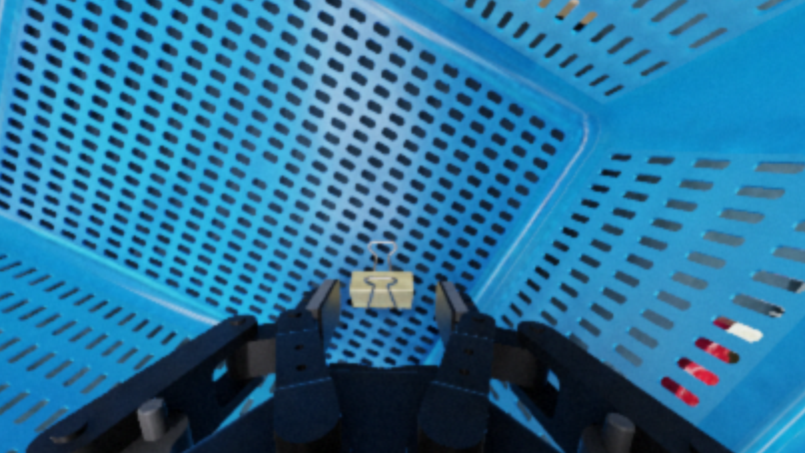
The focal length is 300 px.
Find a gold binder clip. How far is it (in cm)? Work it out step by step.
Pixel: (398, 286)
Edges: (351, 275), (410, 275)
Span in pixels = 410 − 351 = 59 px
Real span ≈ 3.2 cm
Depth = focal length × real span / span in pixels = 300 × 3.2 / 59 = 16.3 cm
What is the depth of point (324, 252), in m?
0.16
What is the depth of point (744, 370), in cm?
7.5
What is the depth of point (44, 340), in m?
0.13
